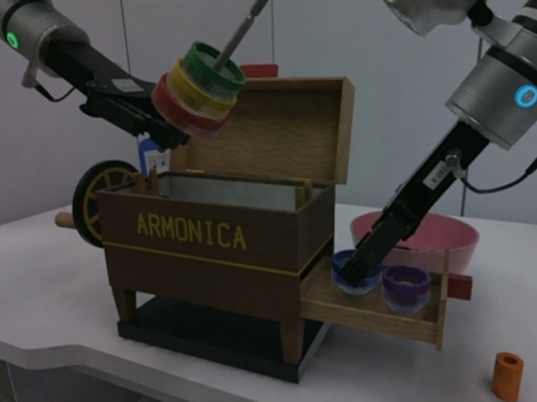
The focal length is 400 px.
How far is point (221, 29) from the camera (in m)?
0.89
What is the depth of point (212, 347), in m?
0.36
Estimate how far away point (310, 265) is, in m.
0.41
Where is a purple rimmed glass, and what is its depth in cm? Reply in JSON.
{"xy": [406, 286], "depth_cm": 30.5}
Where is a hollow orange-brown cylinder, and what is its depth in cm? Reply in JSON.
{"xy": [509, 373], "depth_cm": 31.4}
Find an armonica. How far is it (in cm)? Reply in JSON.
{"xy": [274, 201], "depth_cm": 40.9}
